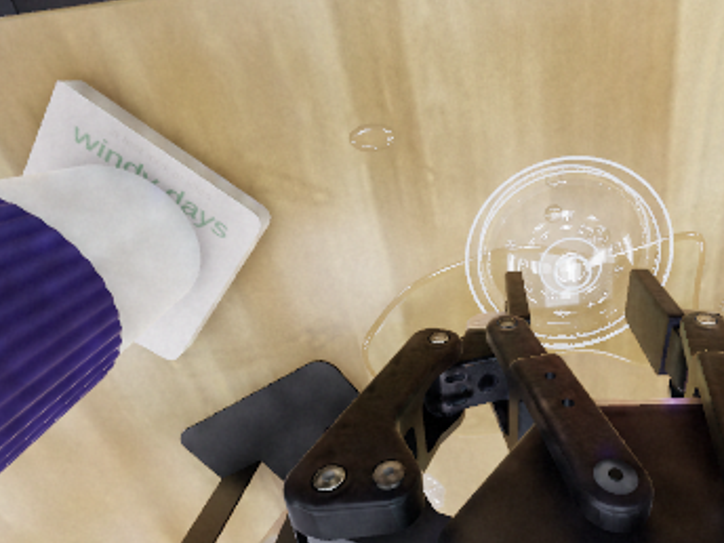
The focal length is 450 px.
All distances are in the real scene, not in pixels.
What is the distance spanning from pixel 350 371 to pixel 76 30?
7.43 inches

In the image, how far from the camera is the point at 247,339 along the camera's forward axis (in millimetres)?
268

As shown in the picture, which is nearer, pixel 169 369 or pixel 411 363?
pixel 411 363

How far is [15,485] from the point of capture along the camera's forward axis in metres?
0.364

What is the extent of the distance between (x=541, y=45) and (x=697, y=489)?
16.8cm

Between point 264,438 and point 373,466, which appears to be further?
point 264,438

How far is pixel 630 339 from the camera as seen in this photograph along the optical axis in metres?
0.208

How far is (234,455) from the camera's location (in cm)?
30.6

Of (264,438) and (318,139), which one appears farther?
(264,438)

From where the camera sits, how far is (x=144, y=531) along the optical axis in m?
0.362

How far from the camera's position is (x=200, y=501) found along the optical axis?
1.104ft

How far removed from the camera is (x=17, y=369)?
0.146m

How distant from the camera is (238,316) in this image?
263 millimetres

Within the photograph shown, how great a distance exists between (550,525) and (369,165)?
17.2 centimetres

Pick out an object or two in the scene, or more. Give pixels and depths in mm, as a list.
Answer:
- white board book [224,245]: 232 mm

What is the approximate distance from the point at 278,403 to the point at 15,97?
0.182 m

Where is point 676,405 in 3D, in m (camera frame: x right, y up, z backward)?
(0.066, -0.028, -0.080)

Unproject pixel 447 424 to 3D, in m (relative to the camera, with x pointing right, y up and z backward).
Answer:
(0.024, -0.041, -0.118)
